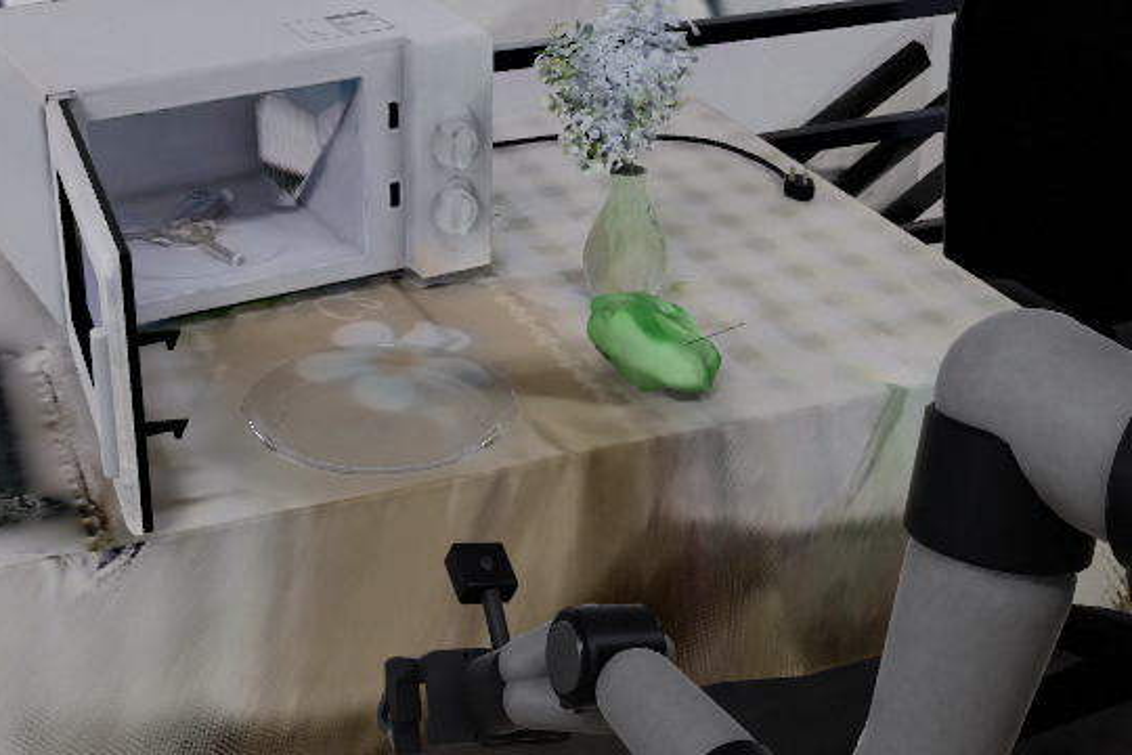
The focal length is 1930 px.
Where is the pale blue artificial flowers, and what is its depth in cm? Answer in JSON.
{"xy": [606, 137], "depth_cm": 187.1}
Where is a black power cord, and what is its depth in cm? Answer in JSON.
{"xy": [808, 187], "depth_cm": 218.4}
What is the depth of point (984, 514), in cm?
86.6
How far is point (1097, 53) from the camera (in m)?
2.324
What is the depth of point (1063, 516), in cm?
85.8
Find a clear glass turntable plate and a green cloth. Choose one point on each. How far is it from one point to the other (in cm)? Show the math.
Clear glass turntable plate: pixel (378, 410), depth ≈ 172.6 cm
Green cloth: pixel (638, 321), depth ≈ 174.0 cm
Difference across the image ≈ 24.7 cm
Depth difference = 174.0 − 172.6 = 1.4 cm
Straight-line distance = √(difference across the image² + depth difference²) = √(24.7² + 1.4²) = 24.7 cm
